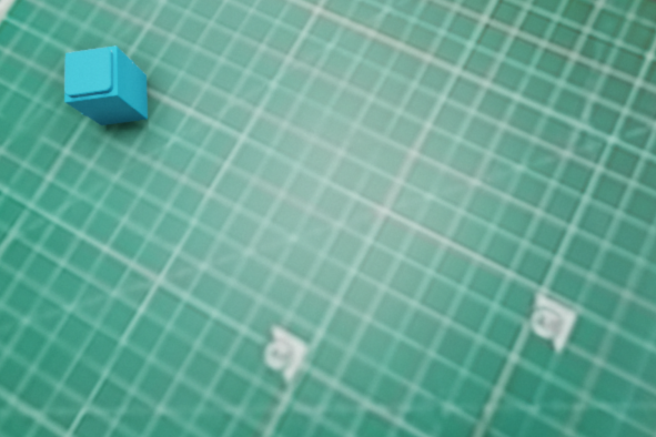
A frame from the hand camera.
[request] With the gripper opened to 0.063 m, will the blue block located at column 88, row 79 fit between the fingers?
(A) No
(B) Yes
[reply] B
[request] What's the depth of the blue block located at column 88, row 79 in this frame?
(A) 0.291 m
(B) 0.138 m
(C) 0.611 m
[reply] B
